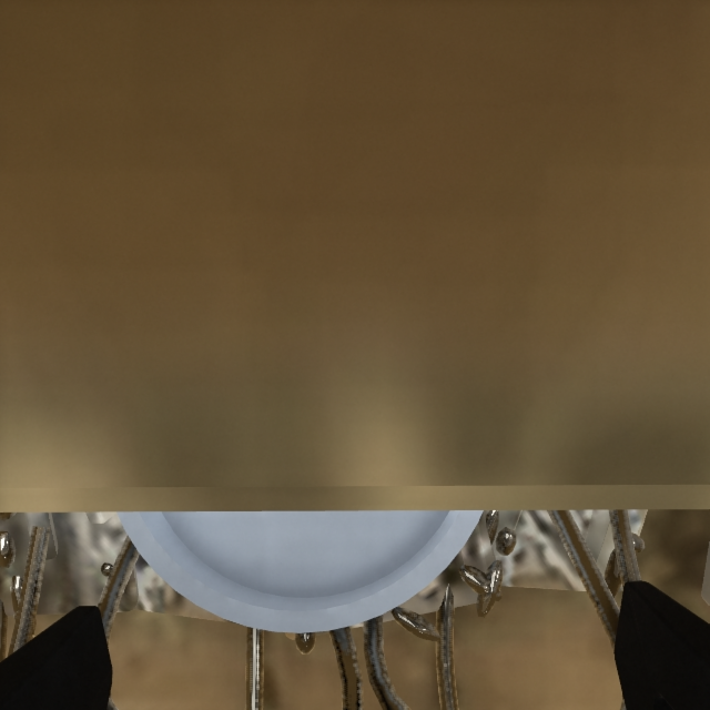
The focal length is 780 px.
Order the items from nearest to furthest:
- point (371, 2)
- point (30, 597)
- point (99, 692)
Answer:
point (371, 2) → point (99, 692) → point (30, 597)

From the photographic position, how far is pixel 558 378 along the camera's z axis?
0.031 metres

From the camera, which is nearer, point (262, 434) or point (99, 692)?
point (262, 434)

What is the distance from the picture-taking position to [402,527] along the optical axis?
12.1 cm

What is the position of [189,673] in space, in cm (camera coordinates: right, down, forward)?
(-3.8, 7.2, 17.6)

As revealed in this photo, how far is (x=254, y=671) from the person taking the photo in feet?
0.476

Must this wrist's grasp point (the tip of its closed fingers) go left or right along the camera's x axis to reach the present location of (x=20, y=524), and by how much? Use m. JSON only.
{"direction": "left", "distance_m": 0.063}

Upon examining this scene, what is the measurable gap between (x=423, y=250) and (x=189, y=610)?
5.43 inches

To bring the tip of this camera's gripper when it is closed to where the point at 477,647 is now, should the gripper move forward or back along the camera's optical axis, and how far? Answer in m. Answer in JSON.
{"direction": "forward", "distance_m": 0.063}

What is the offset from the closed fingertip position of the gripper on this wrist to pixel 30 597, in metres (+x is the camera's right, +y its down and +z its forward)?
(-0.058, 0.004, 0.026)

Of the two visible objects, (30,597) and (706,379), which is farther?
(30,597)

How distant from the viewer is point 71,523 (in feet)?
0.474

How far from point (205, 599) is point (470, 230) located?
0.096 meters

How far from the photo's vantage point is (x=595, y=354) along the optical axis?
0.030m

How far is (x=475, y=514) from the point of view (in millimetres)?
112

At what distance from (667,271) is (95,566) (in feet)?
0.461

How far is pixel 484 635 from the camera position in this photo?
0.172 m

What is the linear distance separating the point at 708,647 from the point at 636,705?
0.023 meters

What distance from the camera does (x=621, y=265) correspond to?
0.094 feet

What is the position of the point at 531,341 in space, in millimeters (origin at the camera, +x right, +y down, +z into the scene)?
(7, -1, 30)

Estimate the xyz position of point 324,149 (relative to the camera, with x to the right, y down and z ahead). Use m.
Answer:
(-0.001, -0.007, 0.027)

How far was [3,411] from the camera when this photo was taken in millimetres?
33

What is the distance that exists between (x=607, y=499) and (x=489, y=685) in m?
0.159

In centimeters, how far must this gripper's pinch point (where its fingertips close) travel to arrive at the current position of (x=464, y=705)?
8.3

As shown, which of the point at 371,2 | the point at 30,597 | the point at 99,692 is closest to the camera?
the point at 371,2
